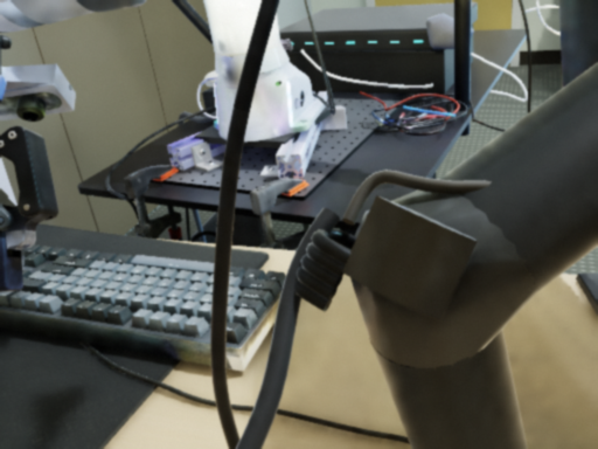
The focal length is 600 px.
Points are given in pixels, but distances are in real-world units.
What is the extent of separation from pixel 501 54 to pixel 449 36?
0.42m

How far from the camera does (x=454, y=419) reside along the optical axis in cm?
18.2

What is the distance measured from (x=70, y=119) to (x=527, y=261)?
222.7cm

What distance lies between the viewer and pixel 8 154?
0.38 metres

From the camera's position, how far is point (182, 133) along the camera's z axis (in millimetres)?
1254

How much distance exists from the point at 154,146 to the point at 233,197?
1005 mm

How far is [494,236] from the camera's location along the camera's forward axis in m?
0.16

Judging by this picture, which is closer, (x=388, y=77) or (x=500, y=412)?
(x=500, y=412)

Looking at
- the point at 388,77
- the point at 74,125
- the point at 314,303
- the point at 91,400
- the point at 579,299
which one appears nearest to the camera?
the point at 314,303

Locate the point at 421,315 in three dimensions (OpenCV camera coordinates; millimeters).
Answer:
(33, 24, 161)

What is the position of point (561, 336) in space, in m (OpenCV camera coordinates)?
(0.232, 0.099, 0.528)

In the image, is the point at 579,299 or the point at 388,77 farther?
the point at 388,77

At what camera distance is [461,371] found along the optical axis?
0.562 feet

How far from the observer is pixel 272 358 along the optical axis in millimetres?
157

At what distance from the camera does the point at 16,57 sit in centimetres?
192.8

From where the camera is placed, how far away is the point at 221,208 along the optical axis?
246mm

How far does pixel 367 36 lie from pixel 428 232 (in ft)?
3.94
